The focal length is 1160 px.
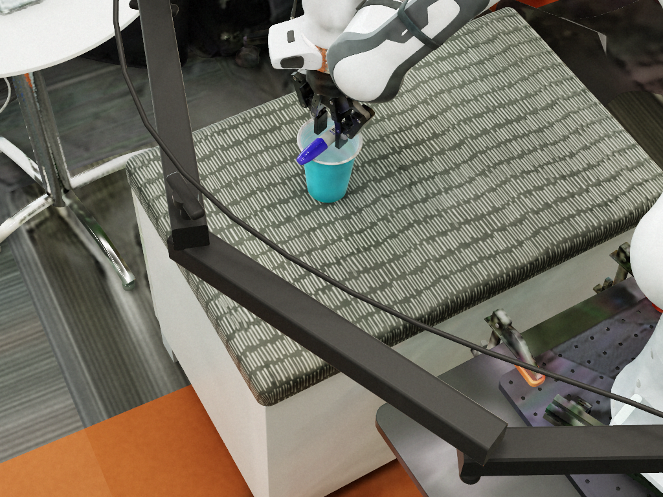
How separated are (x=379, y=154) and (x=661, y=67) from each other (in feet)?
4.000

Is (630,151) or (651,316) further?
(630,151)

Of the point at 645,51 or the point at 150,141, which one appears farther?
the point at 645,51

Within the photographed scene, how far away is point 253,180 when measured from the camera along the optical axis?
5.956ft

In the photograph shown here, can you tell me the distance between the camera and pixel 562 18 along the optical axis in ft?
9.465

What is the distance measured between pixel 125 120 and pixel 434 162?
41.01 inches

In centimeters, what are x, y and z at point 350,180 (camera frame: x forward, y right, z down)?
(182.3, 3.0, -10.8)

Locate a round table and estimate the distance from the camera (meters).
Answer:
(87, 21), 1.805 meters

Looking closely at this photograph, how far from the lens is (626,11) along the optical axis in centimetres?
290.4

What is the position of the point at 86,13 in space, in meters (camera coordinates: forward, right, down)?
(1.815, -0.385, -0.368)

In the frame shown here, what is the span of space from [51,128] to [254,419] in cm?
80.7

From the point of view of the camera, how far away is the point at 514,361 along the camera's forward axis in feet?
2.281

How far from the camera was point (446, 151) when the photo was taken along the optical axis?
1.865 meters

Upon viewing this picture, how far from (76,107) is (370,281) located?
1.219m

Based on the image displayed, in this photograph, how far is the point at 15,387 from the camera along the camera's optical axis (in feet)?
7.410

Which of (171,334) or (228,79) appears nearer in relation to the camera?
(171,334)

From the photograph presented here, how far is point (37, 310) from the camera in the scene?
236.1cm

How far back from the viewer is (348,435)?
1.911 meters
